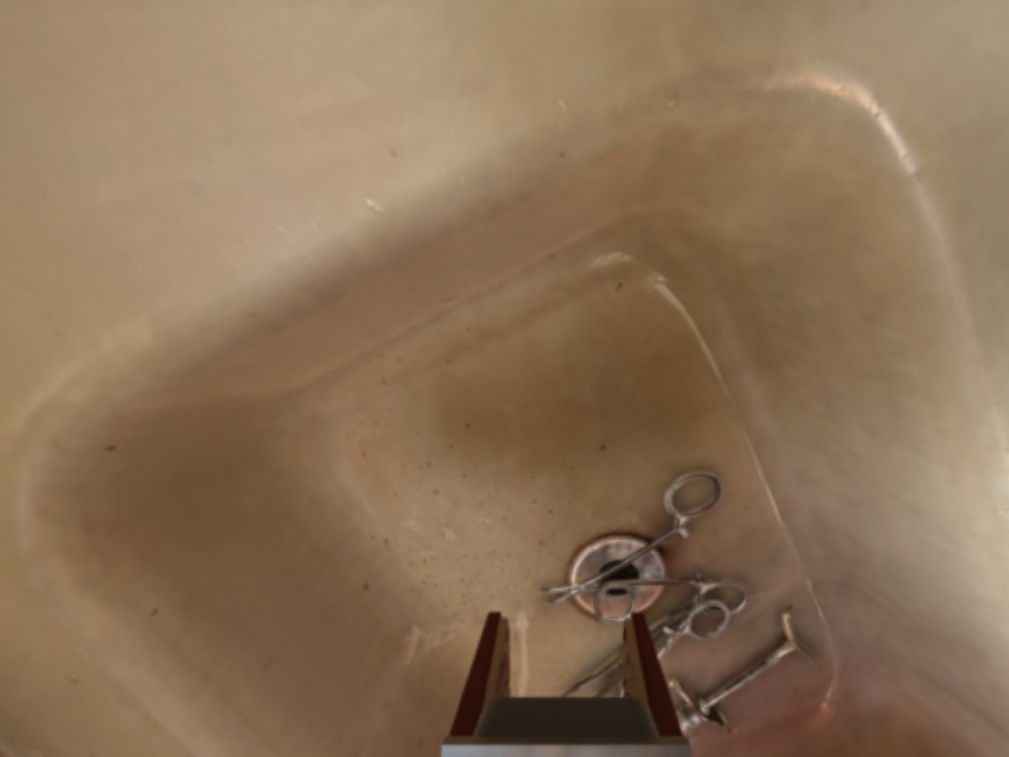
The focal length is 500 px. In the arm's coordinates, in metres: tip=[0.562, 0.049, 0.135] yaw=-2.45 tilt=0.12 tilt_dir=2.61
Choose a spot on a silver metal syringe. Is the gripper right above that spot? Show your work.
Silver metal syringe: at (698, 712)
Spot straight below the gripper: (555, 446)
Gap right in the image ≈ 0.089 m
Gap up in the image ≈ -0.180 m
Image right, in the arm's axes = (cos(yaw), sin(yaw)) = (cos(-2.45), sin(-2.45)) = (-0.770, -0.638)
Image up, in the arm's axes = (-sin(yaw), cos(yaw)) = (0.638, -0.770)
Move = gap right × image right + gap up × image up = 0.089 × (-0.770, -0.638) + (-0.180) × (0.638, -0.770) = (-0.183, 0.082) m
Goal = tip + move = (0.562, 0.049) + (-0.183, 0.082) = (0.379, 0.131) m
Length of the move = √((-0.183)² + 0.082²) = 0.201 m
Lined up (within 0.02 m)? 0.201 ≥ 0.02, so no
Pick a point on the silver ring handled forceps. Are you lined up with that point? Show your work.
Silver ring handled forceps: at (661, 654)
Spot straight below the gripper: (555, 446)
Gap right in the image ≈ 0.063 m
Gap up in the image ≈ -0.133 m
Image right, in the arm's axes = (cos(yaw), sin(yaw)) = (cos(-2.45), sin(-2.45)) = (-0.770, -0.638)
Image up, in the arm's axes = (-sin(yaw), cos(yaw)) = (0.638, -0.770)
Move = gap right × image right + gap up × image up = 0.063 × (-0.770, -0.638) + (-0.133) × (0.638, -0.770) = (-0.133, 0.062) m
Goal = tip + move = (0.562, 0.049) + (-0.133, 0.062) = (0.429, 0.111) m
Length of the move = √((-0.133)² + 0.062²) = 0.147 m
Lined up (within 0.02 m)? 0.147 ≥ 0.02, so no
